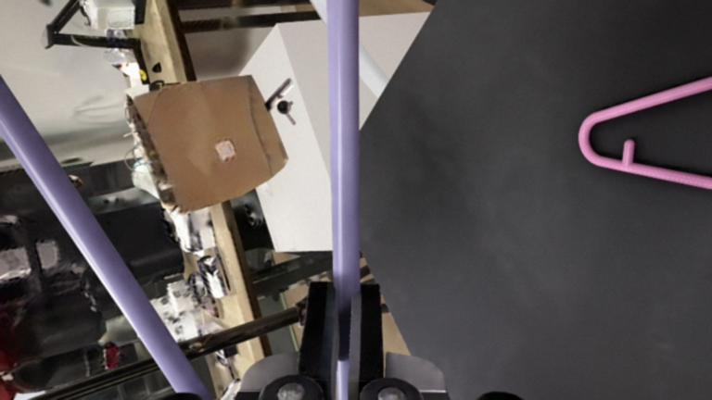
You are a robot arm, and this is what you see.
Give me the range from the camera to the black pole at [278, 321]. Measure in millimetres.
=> Approximately 767 mm.
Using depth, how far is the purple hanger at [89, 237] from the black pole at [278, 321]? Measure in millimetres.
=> Approximately 650 mm.
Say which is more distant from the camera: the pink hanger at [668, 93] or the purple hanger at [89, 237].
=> The pink hanger.
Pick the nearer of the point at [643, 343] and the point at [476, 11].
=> The point at [643, 343].
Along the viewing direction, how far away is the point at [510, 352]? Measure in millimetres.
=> Approximately 532 mm.
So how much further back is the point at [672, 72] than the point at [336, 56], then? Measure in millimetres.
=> Approximately 229 mm.
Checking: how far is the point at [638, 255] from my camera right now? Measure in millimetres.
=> Approximately 396 mm.
